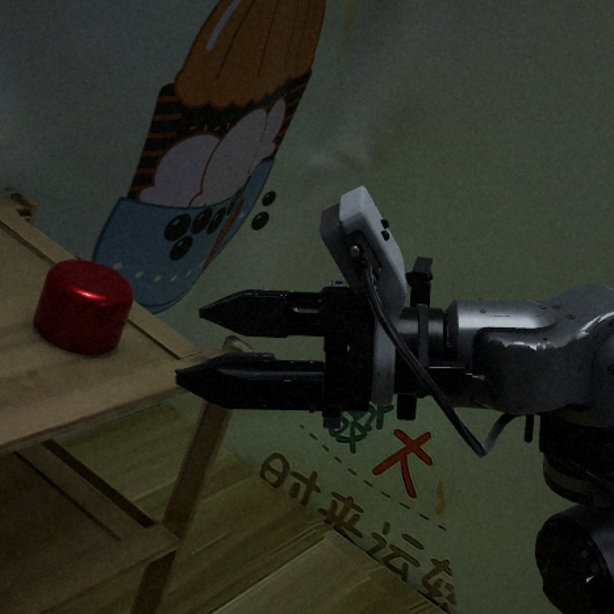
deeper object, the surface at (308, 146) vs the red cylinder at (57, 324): the surface at (308, 146)
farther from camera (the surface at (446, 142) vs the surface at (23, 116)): the surface at (446, 142)
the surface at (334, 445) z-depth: 1108 mm
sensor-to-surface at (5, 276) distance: 688 mm
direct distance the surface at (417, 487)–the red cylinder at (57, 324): 531 mm
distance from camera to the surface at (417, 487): 1071 mm
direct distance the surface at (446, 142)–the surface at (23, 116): 399 mm
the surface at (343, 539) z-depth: 1121 mm
